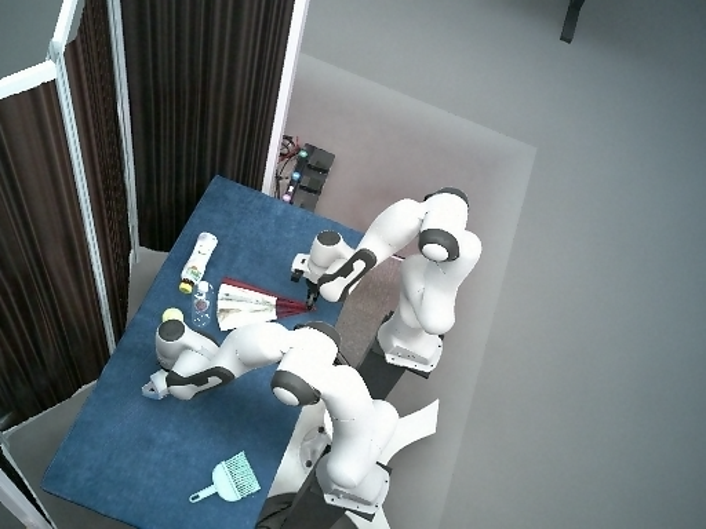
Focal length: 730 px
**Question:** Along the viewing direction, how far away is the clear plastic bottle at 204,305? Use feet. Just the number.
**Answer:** 7.3

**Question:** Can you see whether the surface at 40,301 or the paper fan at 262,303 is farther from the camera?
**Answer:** paper fan at 262,303

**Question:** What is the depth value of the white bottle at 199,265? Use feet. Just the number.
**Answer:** 7.9

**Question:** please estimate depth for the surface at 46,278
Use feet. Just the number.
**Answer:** 6.7

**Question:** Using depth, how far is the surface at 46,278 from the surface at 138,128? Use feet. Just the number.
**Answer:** 2.2

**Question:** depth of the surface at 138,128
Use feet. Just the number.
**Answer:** 8.0

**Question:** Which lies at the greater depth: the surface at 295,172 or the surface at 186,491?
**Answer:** surface at 295,172

